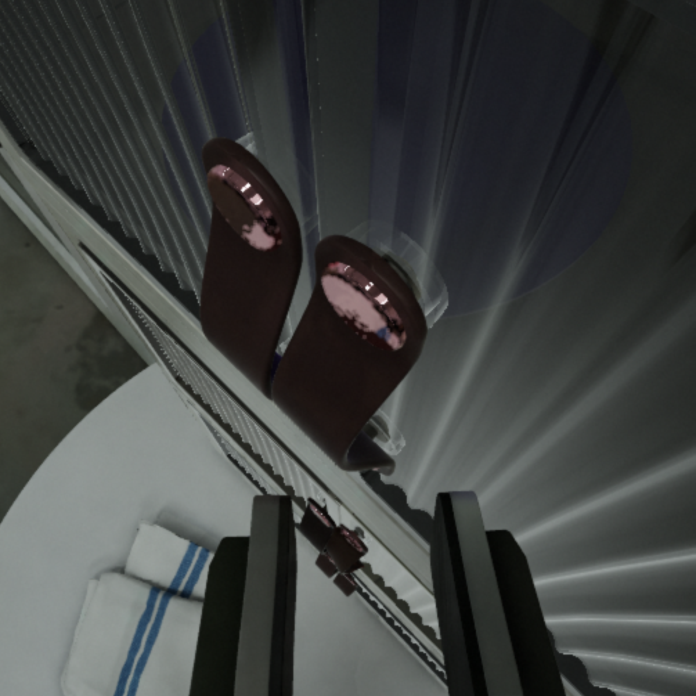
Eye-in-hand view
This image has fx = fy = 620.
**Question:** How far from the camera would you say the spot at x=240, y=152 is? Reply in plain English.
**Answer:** Relative to the camera, the spot at x=240, y=152 sits at a depth of 84 mm.

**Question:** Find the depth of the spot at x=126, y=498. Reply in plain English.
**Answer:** The spot at x=126, y=498 has a depth from the camera of 782 mm.

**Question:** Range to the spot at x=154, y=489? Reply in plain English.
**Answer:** The spot at x=154, y=489 appears at a camera distance of 787 mm.

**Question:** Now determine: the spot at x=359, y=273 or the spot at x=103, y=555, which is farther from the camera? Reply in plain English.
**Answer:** Comparing the spot at x=359, y=273 with the spot at x=103, y=555, the object at greater depth is the spot at x=103, y=555.

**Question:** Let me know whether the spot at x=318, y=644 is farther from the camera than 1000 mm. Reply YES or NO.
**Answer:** NO

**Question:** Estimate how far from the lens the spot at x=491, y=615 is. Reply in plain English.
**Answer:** In this image, the depth of the spot at x=491, y=615 is roughly 94 mm.

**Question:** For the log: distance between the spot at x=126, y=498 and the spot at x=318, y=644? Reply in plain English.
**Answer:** The spot at x=126, y=498 and the spot at x=318, y=644 are 287 mm apart.

